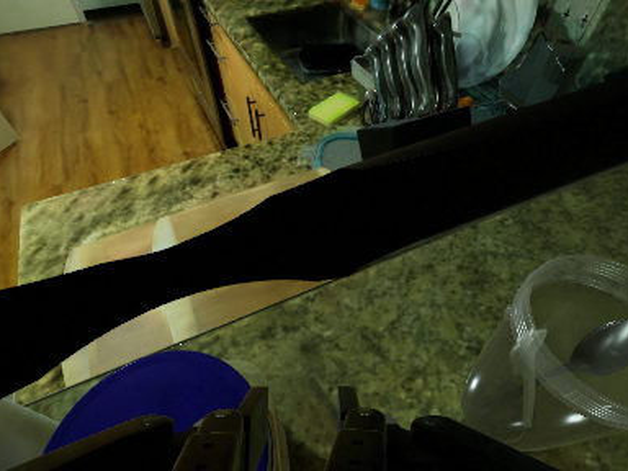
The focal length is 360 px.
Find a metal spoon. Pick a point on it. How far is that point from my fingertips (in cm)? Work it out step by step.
Where the fingertips would meet: pixel (302, 410), depth: about 15.2 cm
Metal spoon: pixel (587, 355), depth: about 24.6 cm
Ahead = object depth - fingertip depth = 24.6 - 15.2 = 9.4 cm
Right of the fingertips: about 18.8 cm
Down from the fingertips: about 0.8 cm
Total distance = sqrt(ahead^2 + right^2 + down^2) = sqrt(9.4^2 + 18.8^2 + 0.8^2) = 21.0 cm
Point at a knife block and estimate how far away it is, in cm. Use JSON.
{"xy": [424, 53], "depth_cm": 48.0}
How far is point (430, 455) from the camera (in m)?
0.097
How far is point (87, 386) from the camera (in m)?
0.367
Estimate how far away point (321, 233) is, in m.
0.020
